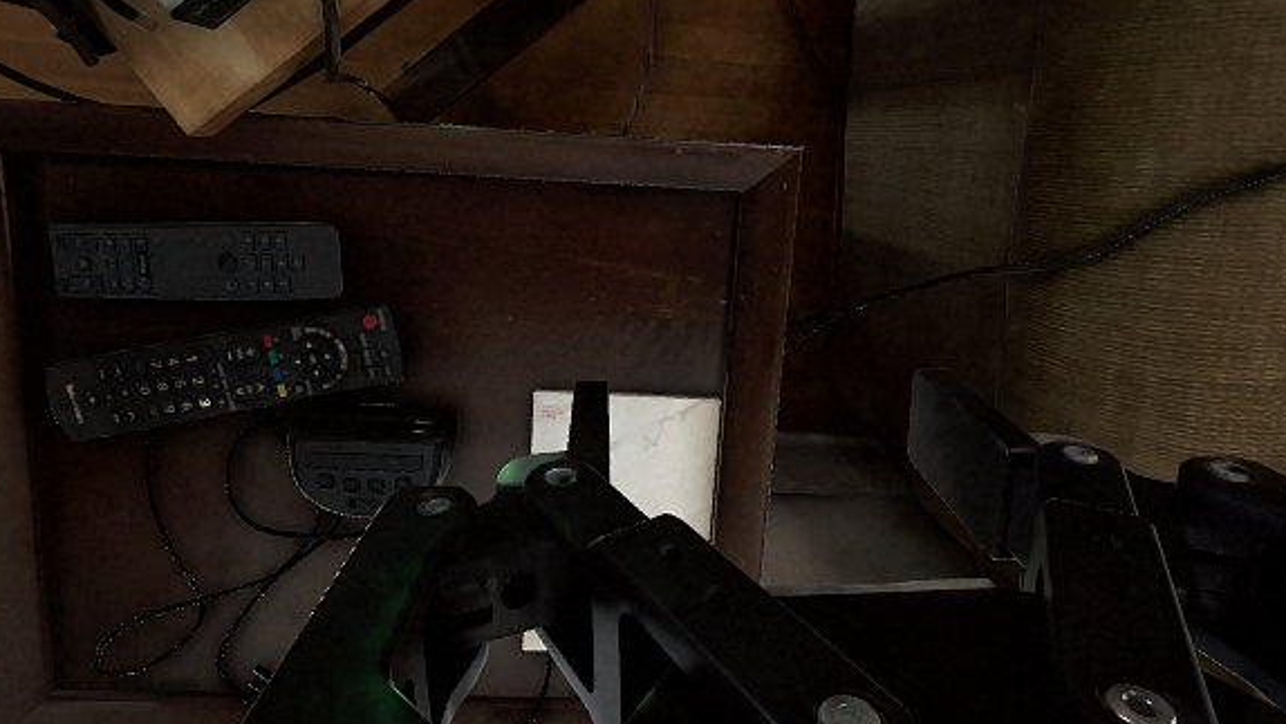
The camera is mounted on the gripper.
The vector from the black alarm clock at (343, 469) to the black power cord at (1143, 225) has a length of 51.6 cm.
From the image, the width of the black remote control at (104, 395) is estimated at 5.0 cm.
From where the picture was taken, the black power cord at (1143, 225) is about 45.9 cm away.
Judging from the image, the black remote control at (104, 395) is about 21.6 cm long.
